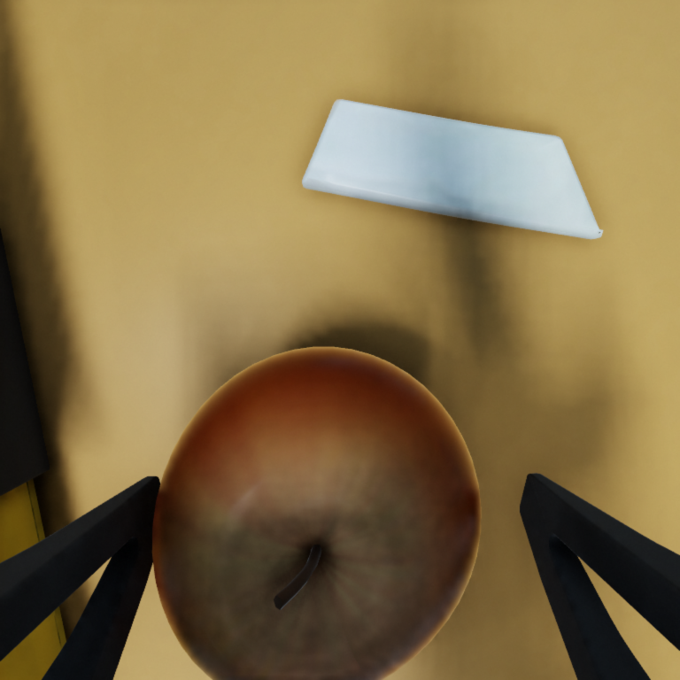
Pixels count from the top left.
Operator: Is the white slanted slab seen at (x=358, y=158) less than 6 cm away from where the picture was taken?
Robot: nope
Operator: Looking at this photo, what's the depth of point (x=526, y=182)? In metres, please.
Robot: Depth: 0.13 m.
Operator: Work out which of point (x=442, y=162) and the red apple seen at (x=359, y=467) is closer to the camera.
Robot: The red apple seen at (x=359, y=467) is nearer.
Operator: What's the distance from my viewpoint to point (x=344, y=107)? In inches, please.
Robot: About 5 in.
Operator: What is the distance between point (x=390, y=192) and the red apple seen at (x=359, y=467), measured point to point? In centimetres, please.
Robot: approx 9 cm
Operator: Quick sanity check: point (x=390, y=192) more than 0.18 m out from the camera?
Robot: nope
